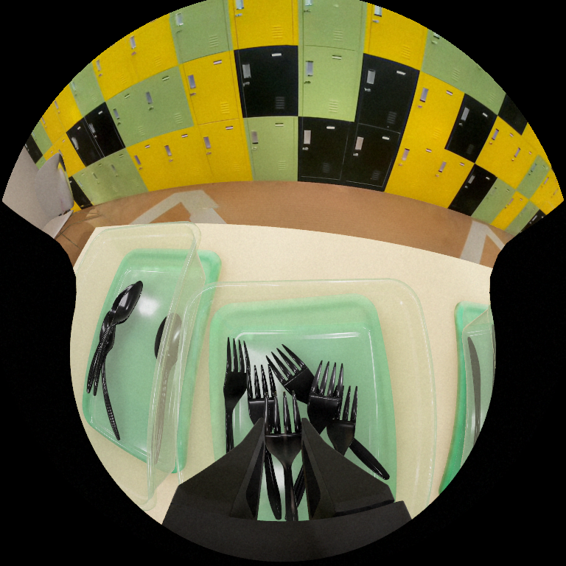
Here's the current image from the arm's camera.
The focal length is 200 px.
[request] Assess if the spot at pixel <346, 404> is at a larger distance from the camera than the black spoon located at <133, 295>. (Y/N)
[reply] N
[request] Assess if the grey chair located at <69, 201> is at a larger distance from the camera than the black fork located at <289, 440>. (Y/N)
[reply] Y
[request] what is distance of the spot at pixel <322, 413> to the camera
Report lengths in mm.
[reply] 124 millimeters
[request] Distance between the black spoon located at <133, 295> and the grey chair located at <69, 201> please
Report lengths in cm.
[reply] 161.9 centimeters
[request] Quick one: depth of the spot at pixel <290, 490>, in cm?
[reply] 8.9 centimeters
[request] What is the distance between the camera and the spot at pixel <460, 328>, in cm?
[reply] 15.7 centimeters
